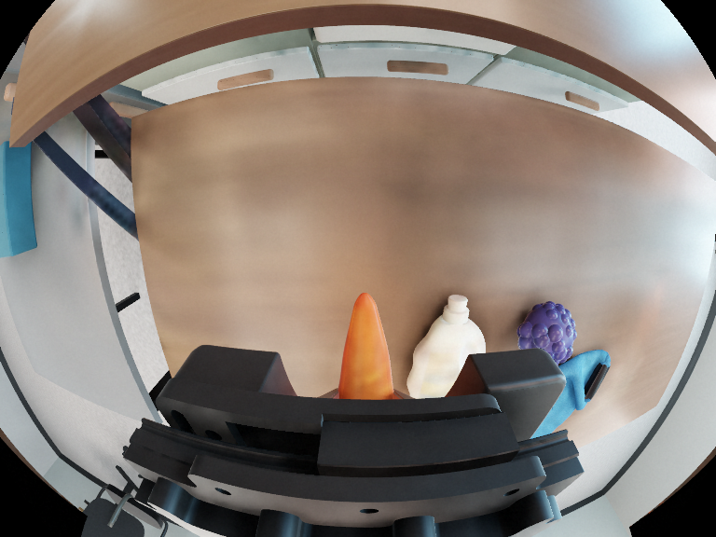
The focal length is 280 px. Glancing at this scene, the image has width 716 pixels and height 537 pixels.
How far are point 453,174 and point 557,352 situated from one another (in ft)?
0.499

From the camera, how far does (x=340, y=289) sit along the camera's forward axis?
0.198 metres

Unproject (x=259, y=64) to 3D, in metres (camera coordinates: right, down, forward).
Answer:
(-0.150, -0.311, 0.328)

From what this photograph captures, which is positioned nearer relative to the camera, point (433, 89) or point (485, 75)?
point (433, 89)

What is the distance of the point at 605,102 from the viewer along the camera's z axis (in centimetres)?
33.1

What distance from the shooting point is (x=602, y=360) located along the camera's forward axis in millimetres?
212

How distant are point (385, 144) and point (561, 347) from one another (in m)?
0.191

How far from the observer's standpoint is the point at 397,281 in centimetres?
19.7

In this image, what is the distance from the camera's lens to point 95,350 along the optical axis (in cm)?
35.5

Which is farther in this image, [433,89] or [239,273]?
[239,273]

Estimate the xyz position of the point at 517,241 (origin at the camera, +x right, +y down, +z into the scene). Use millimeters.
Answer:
(122, -20, 188)

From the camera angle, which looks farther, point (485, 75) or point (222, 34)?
point (485, 75)

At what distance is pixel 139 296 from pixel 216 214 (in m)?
1.230

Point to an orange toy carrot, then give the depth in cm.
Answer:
(369, 341), 12.6 cm

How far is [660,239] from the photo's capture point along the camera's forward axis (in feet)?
0.607

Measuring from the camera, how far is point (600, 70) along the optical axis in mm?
57

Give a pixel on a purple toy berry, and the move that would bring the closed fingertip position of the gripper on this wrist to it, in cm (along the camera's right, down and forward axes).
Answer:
[544,318], offset (13.6, -3.6, 2.2)

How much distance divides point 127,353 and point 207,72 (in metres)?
0.493

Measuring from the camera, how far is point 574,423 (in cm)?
25.9
